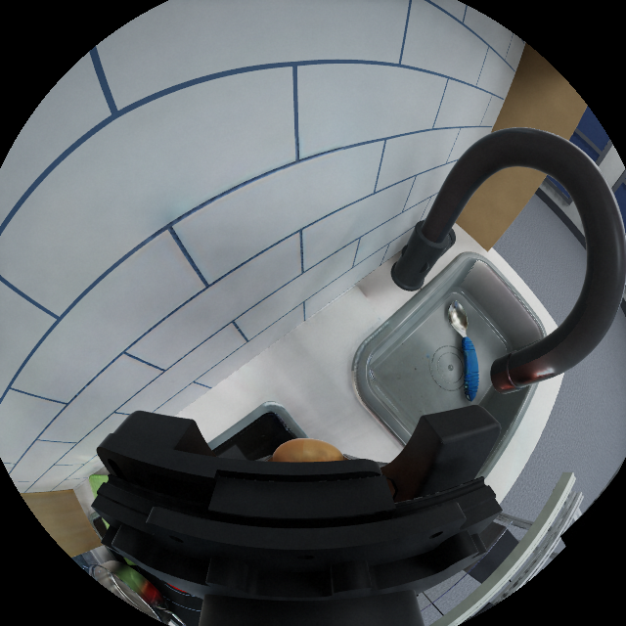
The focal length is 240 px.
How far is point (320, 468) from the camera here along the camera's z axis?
3.4 centimetres

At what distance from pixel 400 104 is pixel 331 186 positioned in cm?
5.4

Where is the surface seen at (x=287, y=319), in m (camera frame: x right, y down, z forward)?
(-0.020, 0.005, 0.178)

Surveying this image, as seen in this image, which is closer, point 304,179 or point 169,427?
point 169,427

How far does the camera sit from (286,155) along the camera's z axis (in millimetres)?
68

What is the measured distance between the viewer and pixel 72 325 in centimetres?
5.2

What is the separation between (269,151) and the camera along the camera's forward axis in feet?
0.205

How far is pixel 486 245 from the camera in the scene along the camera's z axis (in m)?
0.250

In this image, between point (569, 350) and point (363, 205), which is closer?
point (569, 350)

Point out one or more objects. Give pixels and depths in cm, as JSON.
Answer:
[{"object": "spoon", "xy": [472, 380], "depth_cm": 22.8}]

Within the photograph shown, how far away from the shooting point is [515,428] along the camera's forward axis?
0.156m

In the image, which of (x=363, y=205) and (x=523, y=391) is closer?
(x=363, y=205)

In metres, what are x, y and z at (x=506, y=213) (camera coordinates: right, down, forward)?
(0.230, -0.118, 0.199)

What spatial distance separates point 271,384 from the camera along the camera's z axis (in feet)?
0.602

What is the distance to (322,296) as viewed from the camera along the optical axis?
0.631 ft

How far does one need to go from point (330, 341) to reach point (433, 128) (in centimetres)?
17.9

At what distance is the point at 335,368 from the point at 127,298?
159mm

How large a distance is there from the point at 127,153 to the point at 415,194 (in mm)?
182
